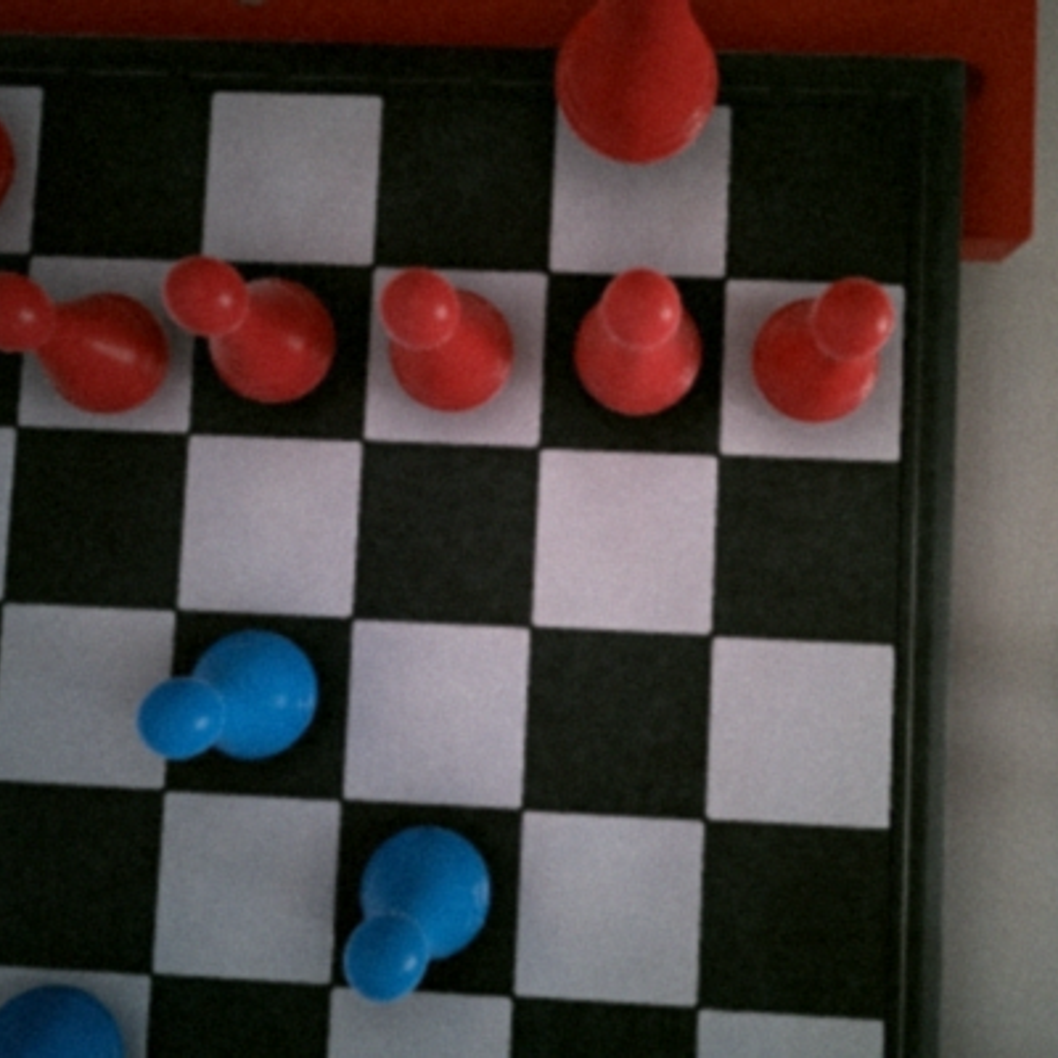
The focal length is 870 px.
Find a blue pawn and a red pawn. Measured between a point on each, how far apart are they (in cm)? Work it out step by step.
Blue pawn: at (403, 905), depth ≈ 9.0 cm
Red pawn: at (117, 371), depth ≈ 10.1 cm
Difference in the image plane ≈ 6.8 cm
Depth difference = 10.1 − 9.0 = 1.1 cm
Straight-line distance = √(difference in the image plane² + depth difference²) = √(6.8² + 1.1²) = 6.9 cm
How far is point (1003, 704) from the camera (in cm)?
11.8
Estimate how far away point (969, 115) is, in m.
0.113
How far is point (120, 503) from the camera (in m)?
0.107
